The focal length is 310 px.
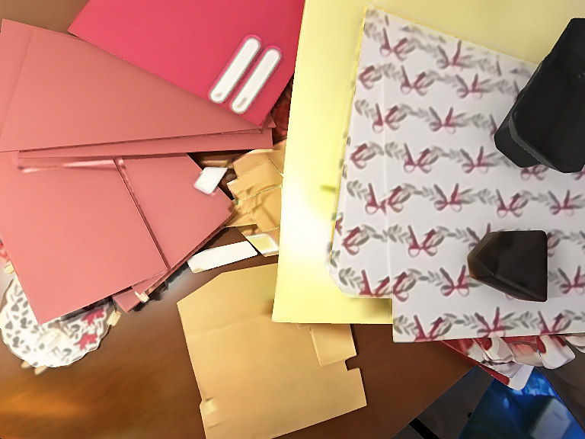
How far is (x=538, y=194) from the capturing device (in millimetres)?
210

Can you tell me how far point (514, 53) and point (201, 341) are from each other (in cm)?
31.8

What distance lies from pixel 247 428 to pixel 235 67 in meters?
0.279

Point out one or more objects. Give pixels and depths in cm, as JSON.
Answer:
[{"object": "dark angular block", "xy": [512, 273], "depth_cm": 17.6}, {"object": "salmon pink envelope", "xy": [144, 149], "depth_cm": 22.2}]

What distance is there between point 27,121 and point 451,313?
29.6cm

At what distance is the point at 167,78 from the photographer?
24.1 cm

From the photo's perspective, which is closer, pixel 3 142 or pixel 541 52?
pixel 3 142

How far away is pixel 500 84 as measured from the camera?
216 mm

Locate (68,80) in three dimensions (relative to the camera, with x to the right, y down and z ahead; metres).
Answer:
(-0.161, -0.100, 0.223)

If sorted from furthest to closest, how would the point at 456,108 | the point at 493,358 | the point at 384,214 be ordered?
the point at 493,358 > the point at 456,108 > the point at 384,214

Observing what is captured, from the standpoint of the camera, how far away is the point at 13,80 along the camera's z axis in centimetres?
21.5

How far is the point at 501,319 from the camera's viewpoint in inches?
7.49

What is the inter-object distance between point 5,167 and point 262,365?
0.789ft

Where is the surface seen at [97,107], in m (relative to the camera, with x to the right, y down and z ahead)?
(-0.139, -0.080, 0.220)

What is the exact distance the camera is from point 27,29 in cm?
23.3

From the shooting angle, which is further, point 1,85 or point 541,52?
point 541,52

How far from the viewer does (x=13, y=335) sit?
225 millimetres

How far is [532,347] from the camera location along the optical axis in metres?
0.220
